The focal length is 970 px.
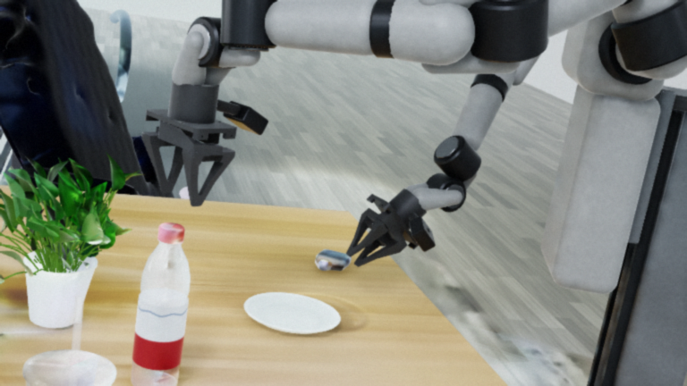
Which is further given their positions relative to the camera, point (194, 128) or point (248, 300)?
point (248, 300)

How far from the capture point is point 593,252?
135.3cm

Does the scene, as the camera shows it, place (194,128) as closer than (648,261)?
Yes

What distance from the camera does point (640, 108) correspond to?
4.267ft

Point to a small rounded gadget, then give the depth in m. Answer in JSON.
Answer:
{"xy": [325, 259], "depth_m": 1.785}

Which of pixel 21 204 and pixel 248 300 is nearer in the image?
pixel 21 204

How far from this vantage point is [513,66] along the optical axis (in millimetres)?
1047

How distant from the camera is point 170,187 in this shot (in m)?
1.217

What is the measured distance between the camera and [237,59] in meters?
1.091

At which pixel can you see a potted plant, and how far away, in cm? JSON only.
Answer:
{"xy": [55, 271], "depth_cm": 134.7}

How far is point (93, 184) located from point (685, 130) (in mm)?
1454

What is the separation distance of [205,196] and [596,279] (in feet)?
1.854

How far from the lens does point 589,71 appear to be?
1283mm

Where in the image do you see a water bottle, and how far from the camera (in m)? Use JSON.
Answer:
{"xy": [164, 297], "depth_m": 1.192}

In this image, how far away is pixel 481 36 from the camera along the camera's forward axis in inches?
39.86

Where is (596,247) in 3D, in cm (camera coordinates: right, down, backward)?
(35.1, 7.6, -135.1)

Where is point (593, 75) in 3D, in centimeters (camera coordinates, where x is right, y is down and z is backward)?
(32.9, -15.5, -128.2)

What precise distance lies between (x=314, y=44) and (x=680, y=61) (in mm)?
461

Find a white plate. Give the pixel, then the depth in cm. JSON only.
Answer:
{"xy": [271, 304], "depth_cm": 157.7}

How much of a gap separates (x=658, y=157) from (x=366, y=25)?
1.755 ft

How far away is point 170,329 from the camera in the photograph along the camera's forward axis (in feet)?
3.957
